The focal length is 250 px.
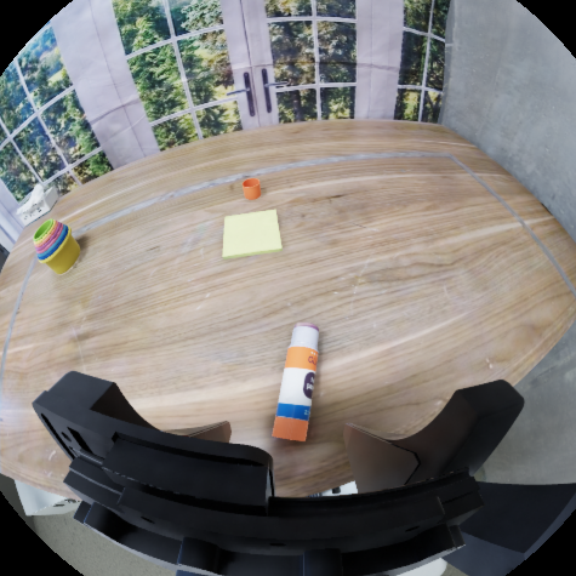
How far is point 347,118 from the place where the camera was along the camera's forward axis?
60.9 centimetres

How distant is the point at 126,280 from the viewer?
0.295 metres

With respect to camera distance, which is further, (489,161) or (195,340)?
(489,161)

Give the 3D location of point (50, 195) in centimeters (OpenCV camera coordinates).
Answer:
(-70.1, -26.4, 45.3)

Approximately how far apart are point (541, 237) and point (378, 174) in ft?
1.262

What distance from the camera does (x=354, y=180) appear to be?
39.4 cm

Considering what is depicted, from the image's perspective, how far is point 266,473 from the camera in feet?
0.103

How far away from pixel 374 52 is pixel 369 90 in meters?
0.125

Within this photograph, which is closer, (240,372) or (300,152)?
(240,372)

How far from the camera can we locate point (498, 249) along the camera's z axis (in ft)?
0.972

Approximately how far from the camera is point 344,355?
22.8 centimetres

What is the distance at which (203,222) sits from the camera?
1.141ft

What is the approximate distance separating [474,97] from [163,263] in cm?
95.6

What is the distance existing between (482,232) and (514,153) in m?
0.442

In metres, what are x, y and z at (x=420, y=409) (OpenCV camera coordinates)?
(0.123, 0.115, 0.191)

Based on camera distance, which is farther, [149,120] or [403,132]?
[403,132]

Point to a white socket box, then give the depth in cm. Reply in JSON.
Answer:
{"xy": [47, 195], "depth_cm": 44.2}

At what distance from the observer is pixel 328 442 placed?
0.184 metres
